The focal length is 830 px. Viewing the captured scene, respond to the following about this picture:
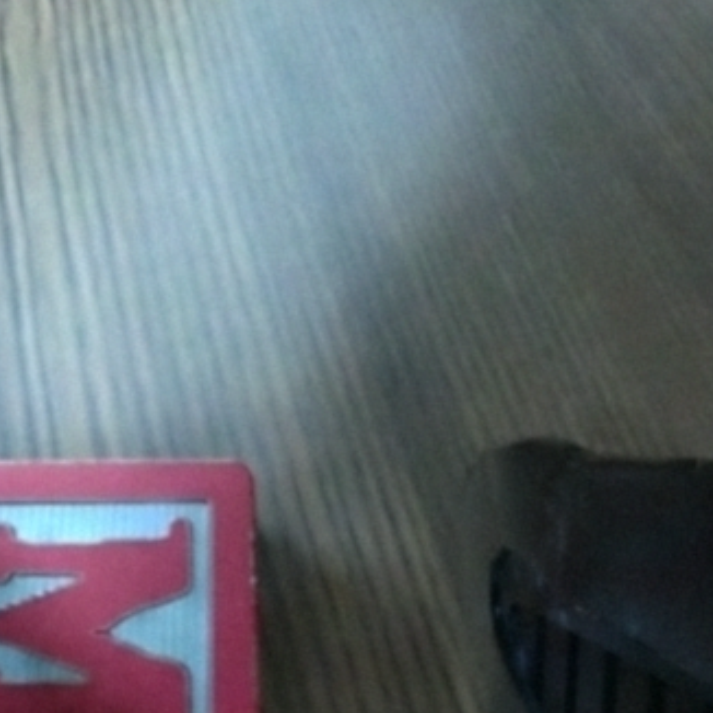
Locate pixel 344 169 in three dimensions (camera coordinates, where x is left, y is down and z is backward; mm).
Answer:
(2, -31, -132)

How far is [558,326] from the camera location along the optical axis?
0.128 m

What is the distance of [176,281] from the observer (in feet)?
0.397

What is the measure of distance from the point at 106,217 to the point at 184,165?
0.050 feet

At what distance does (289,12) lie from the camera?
14.1 centimetres

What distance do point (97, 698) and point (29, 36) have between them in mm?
107

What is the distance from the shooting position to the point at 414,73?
0.459ft

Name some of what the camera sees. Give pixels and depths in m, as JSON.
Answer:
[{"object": "alphabet cube", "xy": [42, 685], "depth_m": 0.075}]

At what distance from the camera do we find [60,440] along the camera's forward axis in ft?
0.364

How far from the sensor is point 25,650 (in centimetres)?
7.5

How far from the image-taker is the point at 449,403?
0.399 feet

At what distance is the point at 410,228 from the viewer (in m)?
0.130

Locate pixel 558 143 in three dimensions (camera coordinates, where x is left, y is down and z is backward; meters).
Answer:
(-0.032, -0.036, -0.139)
